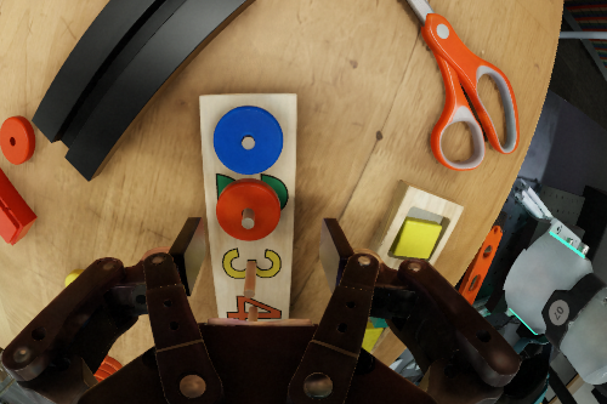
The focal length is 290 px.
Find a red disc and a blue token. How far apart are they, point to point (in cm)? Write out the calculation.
Red disc: pixel (247, 197), depth ≈ 15.9 cm
Blue token: pixel (265, 129), depth ≈ 14.6 cm
Gap across the image ≈ 3.6 cm
Depth gap = 15.9 - 14.6 = 1.3 cm
Distance = √(gap across the image² + depth gap²) = √(3.6² + 1.3²) = 3.8 cm
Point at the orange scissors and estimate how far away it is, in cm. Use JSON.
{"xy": [447, 56], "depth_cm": 13.9}
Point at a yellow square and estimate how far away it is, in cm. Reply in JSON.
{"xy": [421, 245], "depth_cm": 18.3}
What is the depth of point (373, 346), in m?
0.212
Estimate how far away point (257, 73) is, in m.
0.157
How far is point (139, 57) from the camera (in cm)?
13.7
